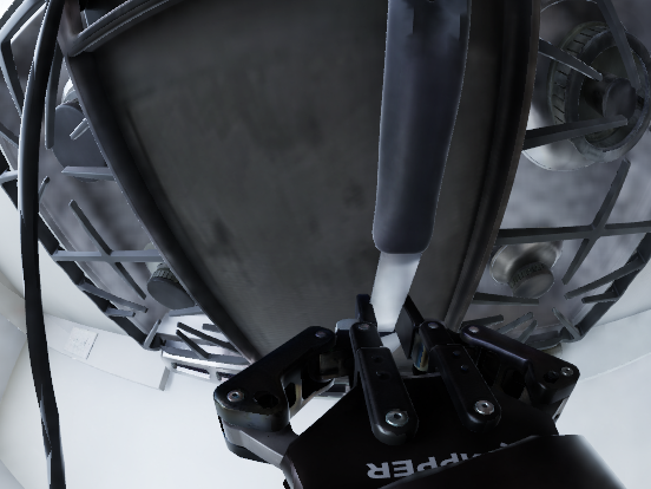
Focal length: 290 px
Depth to the point at x=280, y=149, please.

14.0 centimetres.

How much distance lies between the point at x=645, y=278 and the dark handled utensil near x=416, y=85, point to point?

58.0 centimetres.

quick check: the dark handled utensil near x=416, y=85 or the point at x=645, y=278 closer to cam?

The dark handled utensil near x=416, y=85.

